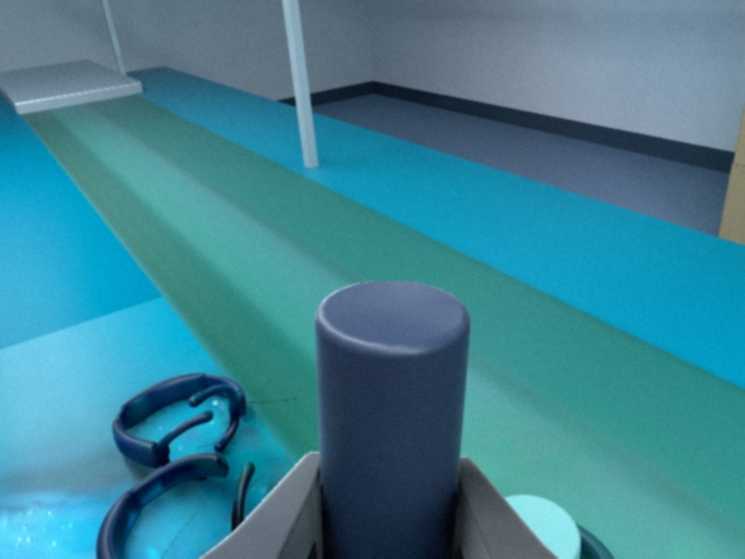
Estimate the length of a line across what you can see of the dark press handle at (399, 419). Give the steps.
True size ~ 2.1 cm
Edge pixels: (318, 419), (463, 419)
Size in the image = 463 - 318 = 145 px
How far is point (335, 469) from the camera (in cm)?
9.0
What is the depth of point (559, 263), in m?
1.099
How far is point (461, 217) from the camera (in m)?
1.321
